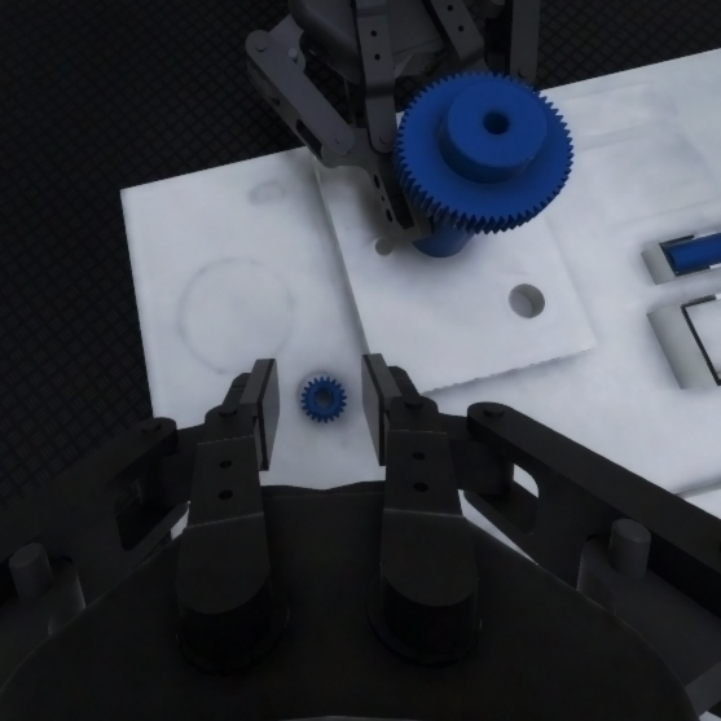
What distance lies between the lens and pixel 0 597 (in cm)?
6.6

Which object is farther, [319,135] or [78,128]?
[78,128]

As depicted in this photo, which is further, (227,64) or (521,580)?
(227,64)

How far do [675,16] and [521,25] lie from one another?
0.600 feet

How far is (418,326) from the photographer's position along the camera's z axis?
0.693 feet

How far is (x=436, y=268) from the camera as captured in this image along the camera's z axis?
216 millimetres

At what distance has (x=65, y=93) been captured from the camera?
0.233 m

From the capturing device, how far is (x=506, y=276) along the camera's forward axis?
21.9 centimetres

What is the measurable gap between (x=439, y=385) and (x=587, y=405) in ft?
0.250

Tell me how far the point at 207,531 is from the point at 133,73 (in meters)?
0.300

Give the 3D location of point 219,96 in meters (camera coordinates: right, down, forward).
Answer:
(-0.089, -0.166, 0.242)

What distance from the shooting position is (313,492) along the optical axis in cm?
8.6

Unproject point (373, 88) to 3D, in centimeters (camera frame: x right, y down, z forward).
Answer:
(0.5, -11.0, 16.3)

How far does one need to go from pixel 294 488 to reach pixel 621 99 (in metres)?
0.297

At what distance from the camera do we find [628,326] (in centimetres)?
23.5

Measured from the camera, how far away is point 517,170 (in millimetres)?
145

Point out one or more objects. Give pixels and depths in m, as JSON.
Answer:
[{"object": "large blue gear", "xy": [476, 165], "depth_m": 0.140}, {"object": "small blue gear", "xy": [315, 413], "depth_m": 0.204}]

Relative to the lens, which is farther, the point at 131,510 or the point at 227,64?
the point at 227,64
